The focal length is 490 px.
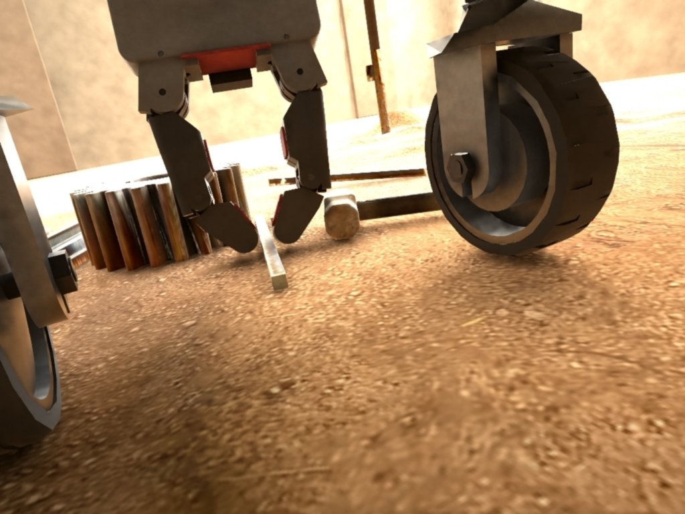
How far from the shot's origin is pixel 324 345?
0.268 metres

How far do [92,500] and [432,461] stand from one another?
0.124 meters

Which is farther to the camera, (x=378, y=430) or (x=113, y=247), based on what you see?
(x=113, y=247)

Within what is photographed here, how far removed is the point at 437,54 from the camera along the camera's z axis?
307mm

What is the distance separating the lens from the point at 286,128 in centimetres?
44.0

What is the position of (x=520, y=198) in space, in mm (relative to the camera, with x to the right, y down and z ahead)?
(116, -38, 320)

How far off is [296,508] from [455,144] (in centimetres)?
24.9

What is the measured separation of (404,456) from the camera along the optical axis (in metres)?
0.173

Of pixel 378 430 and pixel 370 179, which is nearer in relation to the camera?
pixel 378 430

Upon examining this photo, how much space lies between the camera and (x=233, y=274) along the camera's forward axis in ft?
1.377

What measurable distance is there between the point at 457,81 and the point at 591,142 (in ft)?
0.293

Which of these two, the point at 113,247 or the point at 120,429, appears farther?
the point at 113,247

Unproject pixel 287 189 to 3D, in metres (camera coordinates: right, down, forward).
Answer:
(-0.093, -0.115, 0.830)

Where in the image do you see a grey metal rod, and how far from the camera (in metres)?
(264,233), 0.498 metres

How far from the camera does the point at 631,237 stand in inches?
13.90

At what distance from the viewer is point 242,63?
1.502ft

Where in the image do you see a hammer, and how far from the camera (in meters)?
(346, 217), 0.455 meters

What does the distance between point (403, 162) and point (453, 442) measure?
0.785 metres

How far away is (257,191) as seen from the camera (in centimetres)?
85.9
